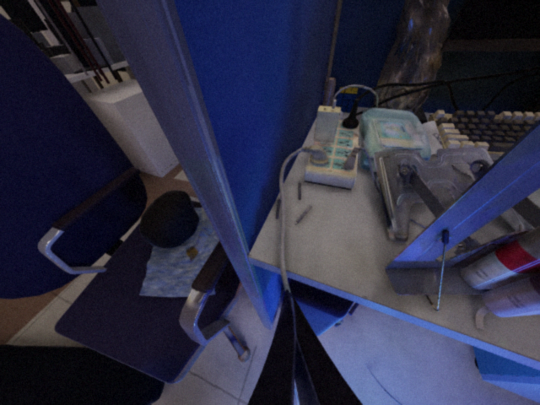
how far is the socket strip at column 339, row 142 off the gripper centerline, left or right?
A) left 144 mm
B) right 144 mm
B) right 144 mm
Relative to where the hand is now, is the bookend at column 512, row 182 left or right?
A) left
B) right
B) right
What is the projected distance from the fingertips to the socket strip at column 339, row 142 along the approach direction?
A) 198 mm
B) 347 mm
B) 347 mm
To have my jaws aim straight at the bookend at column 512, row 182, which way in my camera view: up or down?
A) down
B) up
B) up
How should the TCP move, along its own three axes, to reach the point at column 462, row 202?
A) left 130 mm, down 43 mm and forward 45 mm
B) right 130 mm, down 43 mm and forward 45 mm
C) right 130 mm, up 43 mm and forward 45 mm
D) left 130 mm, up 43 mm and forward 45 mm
C) right 130 mm, up 43 mm and forward 45 mm
